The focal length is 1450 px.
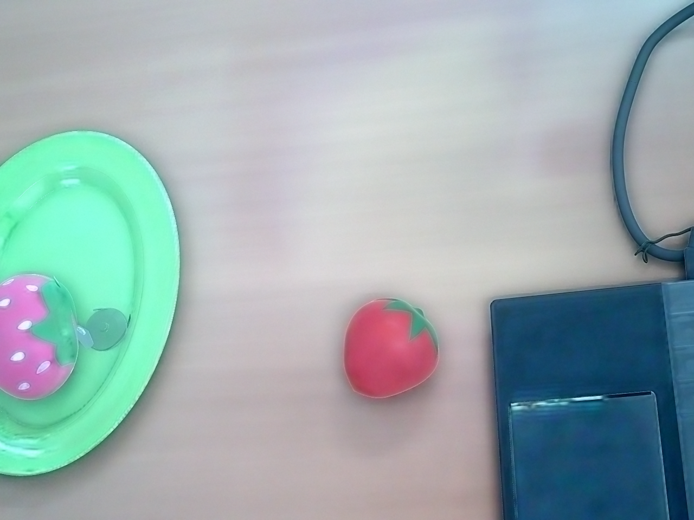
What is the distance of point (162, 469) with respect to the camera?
828mm

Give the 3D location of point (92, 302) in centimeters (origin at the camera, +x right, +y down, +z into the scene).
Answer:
(-15.4, 2.6, 87.9)

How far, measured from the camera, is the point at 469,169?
33.97 inches

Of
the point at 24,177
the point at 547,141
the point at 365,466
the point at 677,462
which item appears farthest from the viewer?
the point at 24,177

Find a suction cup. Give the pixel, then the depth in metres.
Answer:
(107,328), 0.864 metres

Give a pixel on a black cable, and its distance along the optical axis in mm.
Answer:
(660, 253), 807 mm

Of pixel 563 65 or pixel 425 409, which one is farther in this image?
pixel 563 65

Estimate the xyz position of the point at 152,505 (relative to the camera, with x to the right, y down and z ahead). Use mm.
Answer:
(-110, 139, 821)

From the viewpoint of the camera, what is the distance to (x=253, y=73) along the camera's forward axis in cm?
92.5

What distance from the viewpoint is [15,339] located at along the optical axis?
83.1 centimetres

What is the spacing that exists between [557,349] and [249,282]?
19.2 cm

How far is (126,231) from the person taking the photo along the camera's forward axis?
89.4 cm

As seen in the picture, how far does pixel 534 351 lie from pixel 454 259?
0.274 ft

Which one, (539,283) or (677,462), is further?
(539,283)

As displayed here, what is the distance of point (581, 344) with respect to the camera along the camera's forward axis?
78.4cm

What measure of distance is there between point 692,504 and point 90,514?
33.4cm

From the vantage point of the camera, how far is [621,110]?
84.9cm

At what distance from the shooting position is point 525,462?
2.507 ft

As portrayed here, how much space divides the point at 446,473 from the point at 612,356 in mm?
110
